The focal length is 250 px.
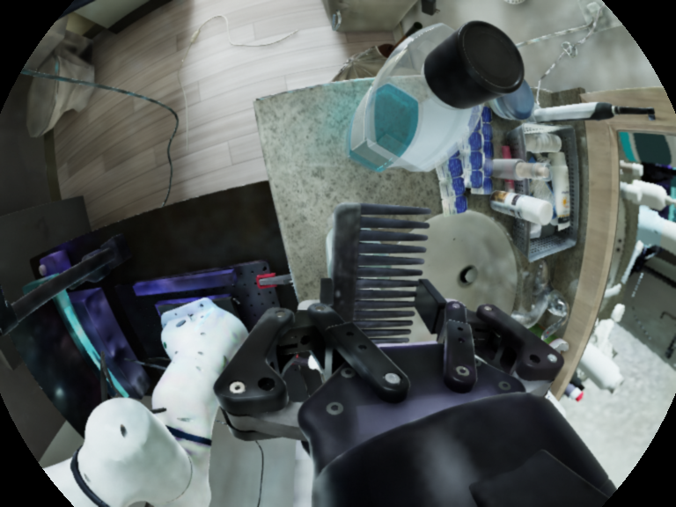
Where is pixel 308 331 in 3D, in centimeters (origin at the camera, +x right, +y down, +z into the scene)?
(-1.4, 3.7, 11.4)

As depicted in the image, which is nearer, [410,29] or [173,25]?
[410,29]

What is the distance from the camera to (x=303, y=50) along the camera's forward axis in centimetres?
91.6

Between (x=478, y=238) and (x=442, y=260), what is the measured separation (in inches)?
4.04

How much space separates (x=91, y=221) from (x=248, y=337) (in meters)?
1.882

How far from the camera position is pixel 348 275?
0.518ft

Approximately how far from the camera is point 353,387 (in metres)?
0.075

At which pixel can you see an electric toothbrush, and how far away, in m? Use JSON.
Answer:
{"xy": [574, 114], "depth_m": 0.216}

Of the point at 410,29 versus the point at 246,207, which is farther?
the point at 410,29

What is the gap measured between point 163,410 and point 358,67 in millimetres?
1134

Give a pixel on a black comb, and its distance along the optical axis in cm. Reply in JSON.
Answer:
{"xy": [343, 287], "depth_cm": 16.0}

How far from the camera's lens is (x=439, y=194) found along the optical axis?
36.0 centimetres

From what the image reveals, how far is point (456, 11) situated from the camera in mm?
446

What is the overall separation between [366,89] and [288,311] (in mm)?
329

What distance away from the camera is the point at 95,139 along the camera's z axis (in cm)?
92.1

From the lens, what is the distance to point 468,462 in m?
0.027

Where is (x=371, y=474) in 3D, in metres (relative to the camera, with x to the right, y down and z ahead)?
(0.006, 0.040, 0.033)

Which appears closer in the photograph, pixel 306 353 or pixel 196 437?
pixel 196 437

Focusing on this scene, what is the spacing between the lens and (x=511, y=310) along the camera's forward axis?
0.471 m
